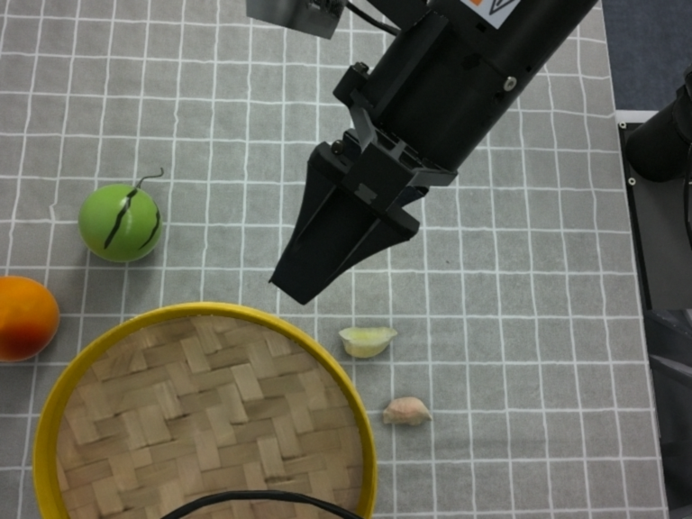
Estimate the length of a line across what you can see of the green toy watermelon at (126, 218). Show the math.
Real size: about 7.3 cm
Opposite edges: (115, 183), (140, 258)
Apparent size = sqrt((140 - 115)^2 + (258 - 183)^2) = 79 px
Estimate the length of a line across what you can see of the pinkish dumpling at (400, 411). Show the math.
Real size: about 4.3 cm
Opposite edges: (383, 411), (428, 411)
Apparent size = 428 - 383 = 45 px
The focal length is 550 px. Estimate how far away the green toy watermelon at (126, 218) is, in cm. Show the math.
Depth = focal length * real size / apparent size = 550 * 7.3 / 79 = 50.8 cm
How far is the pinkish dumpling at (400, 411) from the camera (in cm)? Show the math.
Depth = focal length * real size / apparent size = 550 * 4.3 / 45 = 52.6 cm
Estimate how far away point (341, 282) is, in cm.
56.5
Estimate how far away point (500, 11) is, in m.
0.210
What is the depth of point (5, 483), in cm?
50.0
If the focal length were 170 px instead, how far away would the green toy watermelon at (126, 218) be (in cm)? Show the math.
Depth = focal length * real size / apparent size = 170 * 7.3 / 79 = 15.7 cm
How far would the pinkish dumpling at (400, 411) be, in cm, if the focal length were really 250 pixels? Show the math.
Depth = focal length * real size / apparent size = 250 * 4.3 / 45 = 23.9 cm
